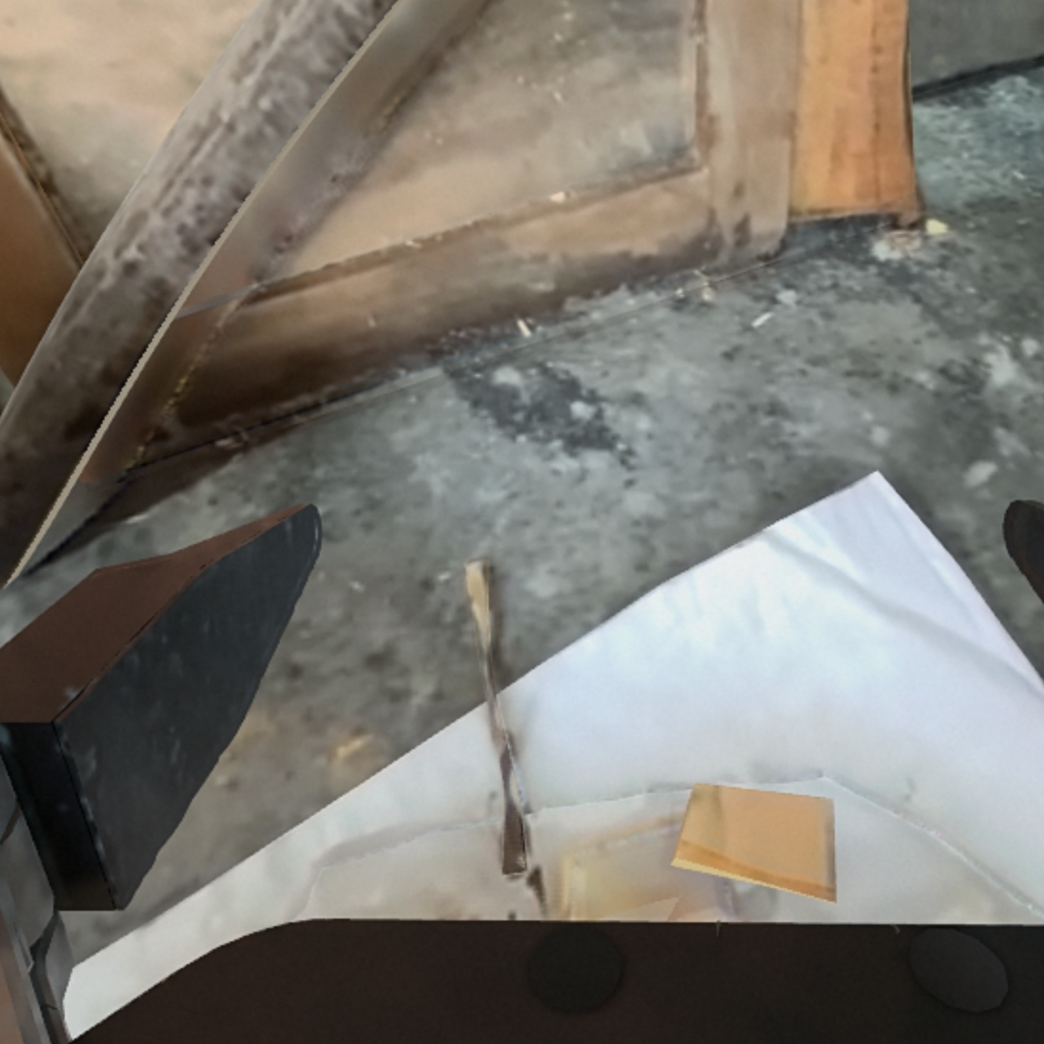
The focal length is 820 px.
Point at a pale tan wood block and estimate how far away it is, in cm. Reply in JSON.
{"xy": [725, 816], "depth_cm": 27.2}
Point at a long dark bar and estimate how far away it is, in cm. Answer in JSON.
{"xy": [58, 404], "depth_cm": 30.4}
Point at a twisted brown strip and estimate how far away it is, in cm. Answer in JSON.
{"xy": [510, 866], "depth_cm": 27.6}
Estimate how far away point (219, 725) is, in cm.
9.0
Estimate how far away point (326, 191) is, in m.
0.348
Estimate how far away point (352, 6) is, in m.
0.263
